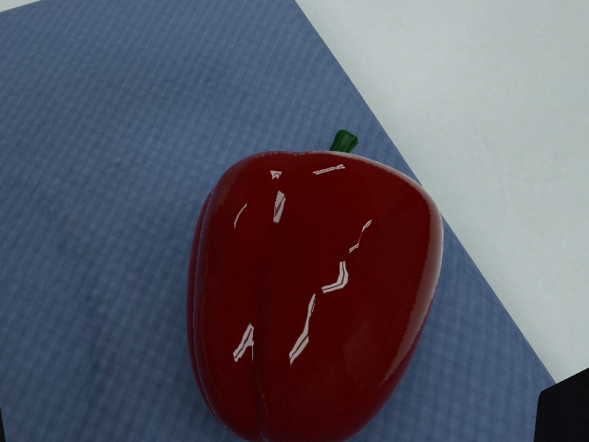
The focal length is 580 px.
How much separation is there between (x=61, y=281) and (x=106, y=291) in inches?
0.77

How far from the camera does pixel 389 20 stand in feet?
1.20

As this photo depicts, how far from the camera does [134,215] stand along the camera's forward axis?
9.79 inches

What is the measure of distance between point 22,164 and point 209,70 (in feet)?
0.32

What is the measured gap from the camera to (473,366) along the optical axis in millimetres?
206

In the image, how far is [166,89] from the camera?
285 millimetres

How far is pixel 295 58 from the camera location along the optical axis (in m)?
0.29

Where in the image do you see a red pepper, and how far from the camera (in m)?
(273, 309), 0.156 m

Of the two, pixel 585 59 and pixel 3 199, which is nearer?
pixel 3 199

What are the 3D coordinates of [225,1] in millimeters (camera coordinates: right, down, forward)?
(-38, -120, 316)

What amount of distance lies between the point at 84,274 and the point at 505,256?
189mm

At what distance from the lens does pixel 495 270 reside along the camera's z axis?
0.894ft

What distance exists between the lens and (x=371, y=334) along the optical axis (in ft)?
0.51

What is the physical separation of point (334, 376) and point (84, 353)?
110mm

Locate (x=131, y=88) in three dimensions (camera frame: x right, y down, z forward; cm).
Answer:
(-8.0, -6.5, 28.7)

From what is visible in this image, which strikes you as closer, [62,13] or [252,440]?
[252,440]

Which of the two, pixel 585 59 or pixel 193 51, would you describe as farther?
pixel 585 59

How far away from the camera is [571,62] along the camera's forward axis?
336 millimetres
